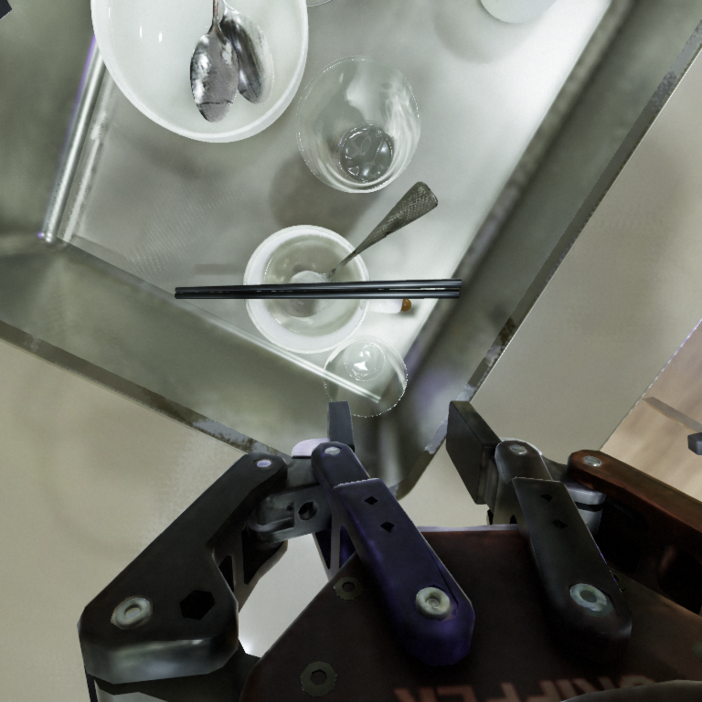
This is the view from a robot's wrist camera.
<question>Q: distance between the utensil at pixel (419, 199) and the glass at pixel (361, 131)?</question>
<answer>The distance of the utensil at pixel (419, 199) from the glass at pixel (361, 131) is about 5.8 inches.</answer>
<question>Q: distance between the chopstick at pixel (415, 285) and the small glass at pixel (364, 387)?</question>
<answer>The distance of the chopstick at pixel (415, 285) from the small glass at pixel (364, 387) is about 5.2 inches.</answer>
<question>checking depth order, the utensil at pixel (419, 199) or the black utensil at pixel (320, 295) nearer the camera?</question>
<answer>For the utensil at pixel (419, 199) versus the black utensil at pixel (320, 295), closer to the camera is the utensil.</answer>
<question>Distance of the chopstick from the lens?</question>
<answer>The range from the camera to the chopstick is 14.1 inches.</answer>
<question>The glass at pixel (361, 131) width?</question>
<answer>To fit around the glass at pixel (361, 131), the fingers should spread 3.4 inches.</answer>
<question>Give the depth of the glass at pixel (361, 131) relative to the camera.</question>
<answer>The depth of the glass at pixel (361, 131) is 15.7 inches.</answer>
